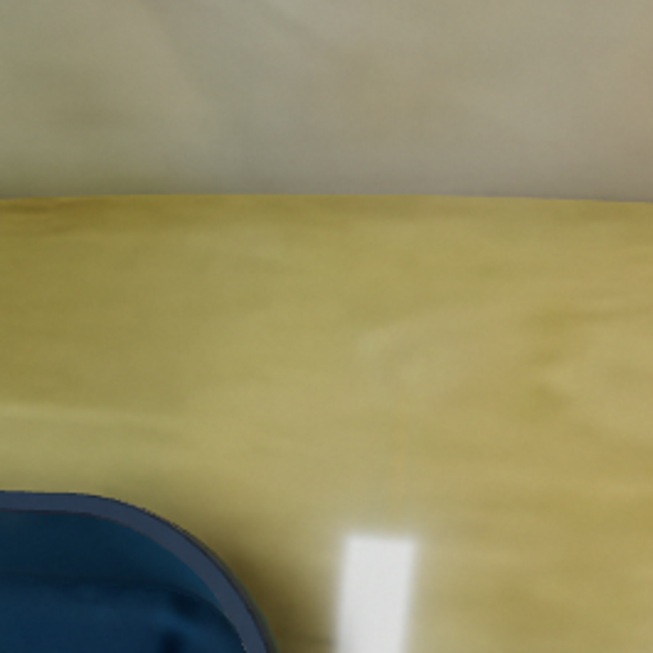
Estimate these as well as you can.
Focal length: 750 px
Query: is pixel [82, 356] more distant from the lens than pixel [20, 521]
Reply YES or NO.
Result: YES
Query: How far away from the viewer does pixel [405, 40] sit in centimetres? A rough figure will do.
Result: About 17 centimeters from the camera.
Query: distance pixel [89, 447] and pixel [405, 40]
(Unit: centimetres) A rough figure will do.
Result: They're about 15 centimeters apart.
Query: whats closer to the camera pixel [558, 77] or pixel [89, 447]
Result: Pixel [558, 77] is nearer.
